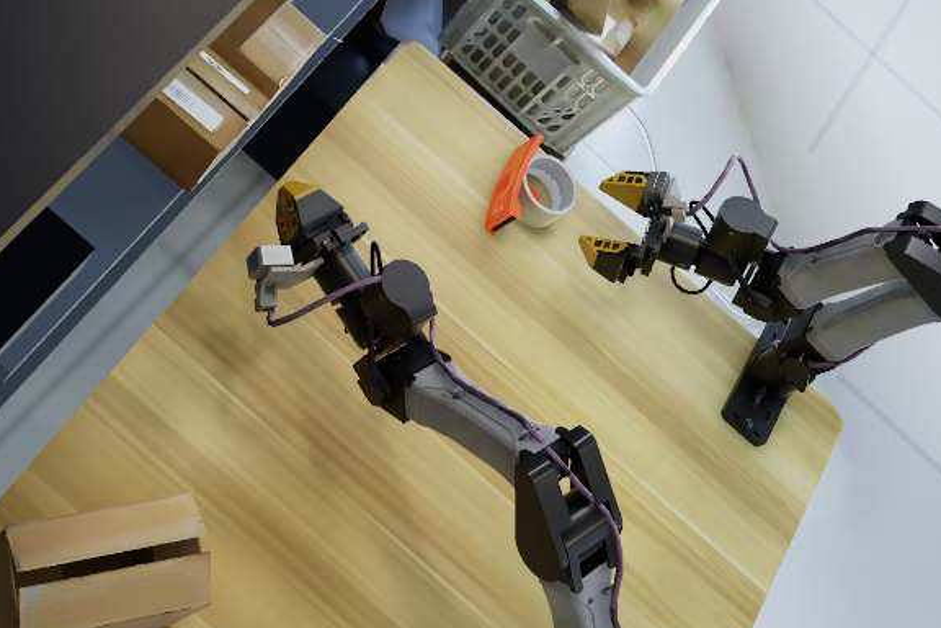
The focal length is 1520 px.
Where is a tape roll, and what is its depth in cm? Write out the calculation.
Pixel: (526, 205)
Endpoints: (487, 212), (566, 165)
Size in the image = sqrt((566 - 487)**2 + (212 - 165)**2) = 92 px
True size ~ 12.7 cm
Depth = focal length * true size / size in the image = 1520 * 12.7 / 92 = 209.8 cm
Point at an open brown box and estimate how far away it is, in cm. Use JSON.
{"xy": [84, 581], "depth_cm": 142.0}
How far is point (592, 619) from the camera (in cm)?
152.1
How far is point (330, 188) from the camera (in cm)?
191.7
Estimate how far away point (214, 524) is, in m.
1.656
